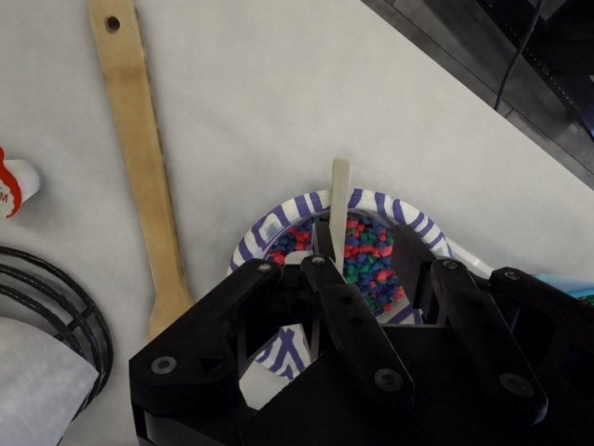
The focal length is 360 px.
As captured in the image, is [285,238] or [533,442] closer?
[533,442]

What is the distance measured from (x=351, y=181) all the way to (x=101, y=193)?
0.552ft

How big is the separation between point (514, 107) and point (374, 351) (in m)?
1.210

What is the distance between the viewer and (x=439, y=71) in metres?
0.215

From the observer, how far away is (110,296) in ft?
0.891

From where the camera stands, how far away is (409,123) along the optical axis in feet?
0.741

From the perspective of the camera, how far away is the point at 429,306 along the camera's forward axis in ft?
0.426

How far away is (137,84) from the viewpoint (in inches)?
8.23

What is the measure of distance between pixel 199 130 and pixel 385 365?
193 millimetres

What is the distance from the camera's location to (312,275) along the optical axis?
115mm

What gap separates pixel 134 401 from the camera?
7.8 centimetres

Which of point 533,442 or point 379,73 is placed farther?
point 379,73

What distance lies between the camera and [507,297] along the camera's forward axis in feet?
0.388

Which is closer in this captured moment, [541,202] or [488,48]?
[541,202]

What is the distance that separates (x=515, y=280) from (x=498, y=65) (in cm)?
111.8

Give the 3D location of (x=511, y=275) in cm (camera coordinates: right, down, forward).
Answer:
(7.1, 1.7, 12.0)

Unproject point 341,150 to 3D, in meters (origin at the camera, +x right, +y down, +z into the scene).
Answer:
(0.029, -0.046, 0.232)
